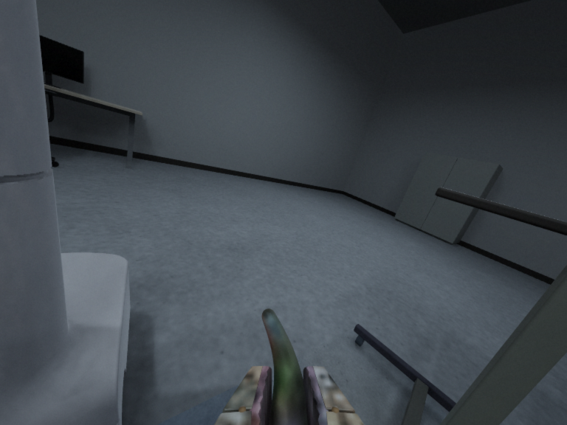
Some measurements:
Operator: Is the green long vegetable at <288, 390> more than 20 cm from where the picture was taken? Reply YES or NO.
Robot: NO.
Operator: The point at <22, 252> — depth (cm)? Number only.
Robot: 27.6
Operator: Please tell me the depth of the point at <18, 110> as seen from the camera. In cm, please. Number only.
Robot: 23.6
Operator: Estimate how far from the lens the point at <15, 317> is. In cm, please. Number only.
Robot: 29.2
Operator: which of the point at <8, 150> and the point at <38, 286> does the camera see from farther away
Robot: point at <38, 286>
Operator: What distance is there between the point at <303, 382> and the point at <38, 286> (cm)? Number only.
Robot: 42.5
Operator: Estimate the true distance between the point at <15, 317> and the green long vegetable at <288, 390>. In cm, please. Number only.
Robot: 42.7
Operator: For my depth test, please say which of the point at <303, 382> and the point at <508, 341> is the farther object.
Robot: point at <508, 341>
